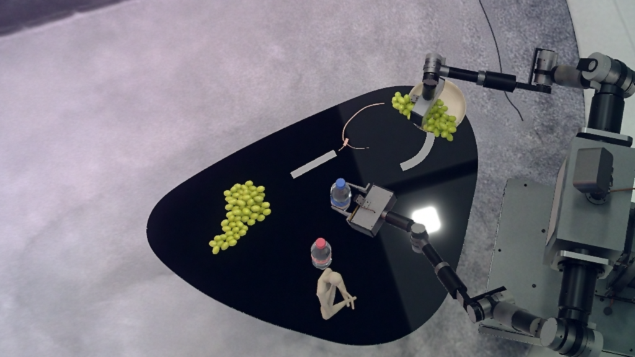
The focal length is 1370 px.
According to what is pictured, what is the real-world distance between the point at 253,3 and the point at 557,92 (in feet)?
3.859

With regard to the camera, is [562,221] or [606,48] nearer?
[562,221]

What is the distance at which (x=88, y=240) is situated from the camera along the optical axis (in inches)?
191.11

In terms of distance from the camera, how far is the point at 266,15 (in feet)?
16.783

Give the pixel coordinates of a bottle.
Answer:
(323,258)

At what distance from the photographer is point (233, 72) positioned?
16.555 feet

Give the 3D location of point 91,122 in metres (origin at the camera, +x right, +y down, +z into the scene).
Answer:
(-0.826, -0.205, 4.994)

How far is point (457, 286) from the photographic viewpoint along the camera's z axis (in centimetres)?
406.2

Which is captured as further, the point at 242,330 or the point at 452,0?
the point at 452,0

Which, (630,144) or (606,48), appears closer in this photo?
(630,144)

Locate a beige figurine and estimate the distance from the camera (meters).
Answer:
(328, 311), 4.255 meters

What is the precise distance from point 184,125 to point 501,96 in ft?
3.819

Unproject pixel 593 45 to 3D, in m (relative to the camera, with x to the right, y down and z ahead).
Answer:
(1.020, -0.492, 5.060)

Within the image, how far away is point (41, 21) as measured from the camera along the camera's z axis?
512.4cm

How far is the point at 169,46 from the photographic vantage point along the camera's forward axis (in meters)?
5.082

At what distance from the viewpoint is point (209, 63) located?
505.8 centimetres

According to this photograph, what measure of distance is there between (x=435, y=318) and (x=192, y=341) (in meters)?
0.846

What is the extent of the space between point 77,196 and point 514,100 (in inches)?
63.75

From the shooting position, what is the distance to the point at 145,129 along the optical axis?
4981 millimetres
